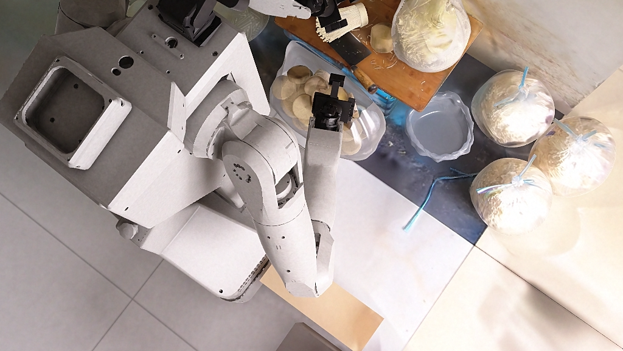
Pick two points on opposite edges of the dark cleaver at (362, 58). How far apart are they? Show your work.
Physical size ~ 8.6 cm
Edges: (350, 68), (371, 51)
Apparent size = sqrt((371 - 350)**2 + (68 - 51)**2) = 27 px
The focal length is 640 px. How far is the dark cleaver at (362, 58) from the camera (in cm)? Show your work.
Depth = focal length * physical size / apparent size = 640 * 8.6 / 27 = 203.9 cm
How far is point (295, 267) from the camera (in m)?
1.33
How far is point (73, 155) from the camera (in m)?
0.94
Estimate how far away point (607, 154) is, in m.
1.96
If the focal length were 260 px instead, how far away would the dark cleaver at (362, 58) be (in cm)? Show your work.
Depth = focal length * physical size / apparent size = 260 * 8.6 / 27 = 82.8 cm
